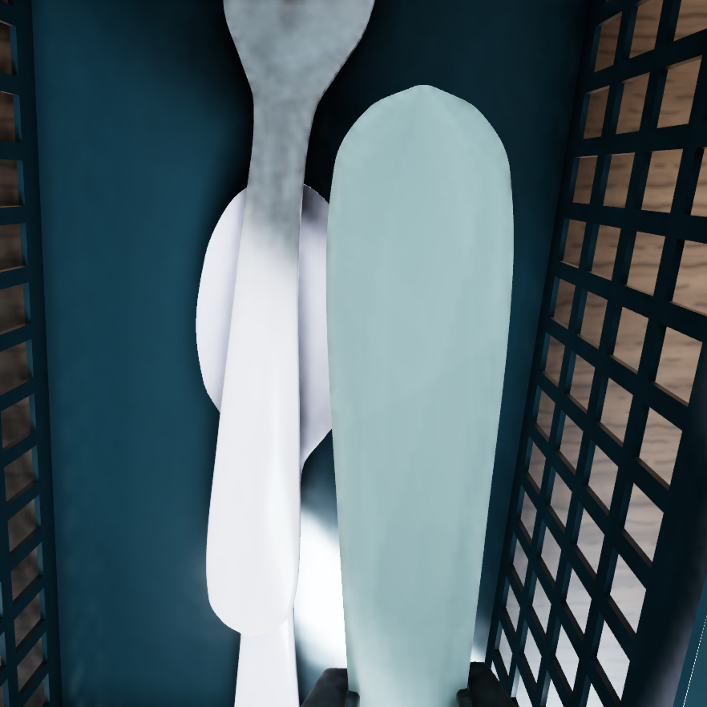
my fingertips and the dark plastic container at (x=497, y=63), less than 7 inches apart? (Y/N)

Y

